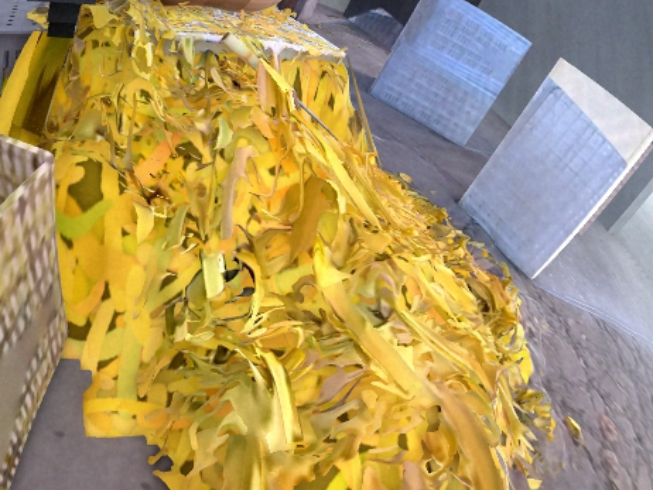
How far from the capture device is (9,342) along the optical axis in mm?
287

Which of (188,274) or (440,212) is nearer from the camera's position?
(188,274)

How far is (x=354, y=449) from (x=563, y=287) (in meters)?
1.159

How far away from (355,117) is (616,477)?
1.118 meters

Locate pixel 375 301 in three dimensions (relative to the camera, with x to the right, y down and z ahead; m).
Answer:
(0.069, 0.081, 0.572)

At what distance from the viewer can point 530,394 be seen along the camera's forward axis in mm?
715

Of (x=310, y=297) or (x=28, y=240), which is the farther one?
(x=310, y=297)

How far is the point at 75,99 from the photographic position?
48.6 cm

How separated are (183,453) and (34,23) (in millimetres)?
597

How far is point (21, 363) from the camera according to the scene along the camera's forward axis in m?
0.320

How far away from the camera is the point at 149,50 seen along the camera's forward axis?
1.735 ft

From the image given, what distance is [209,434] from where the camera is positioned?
370 mm

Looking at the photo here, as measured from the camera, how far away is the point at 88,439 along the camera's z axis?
382 millimetres

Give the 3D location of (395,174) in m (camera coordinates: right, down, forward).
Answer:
(0.205, -0.215, 1.201)

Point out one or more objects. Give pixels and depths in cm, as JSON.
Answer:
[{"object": "crate", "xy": [530, 196], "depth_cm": 108.6}]

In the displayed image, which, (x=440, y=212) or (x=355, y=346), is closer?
(x=355, y=346)

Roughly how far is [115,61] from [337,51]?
0.524m

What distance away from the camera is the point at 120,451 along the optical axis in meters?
0.392
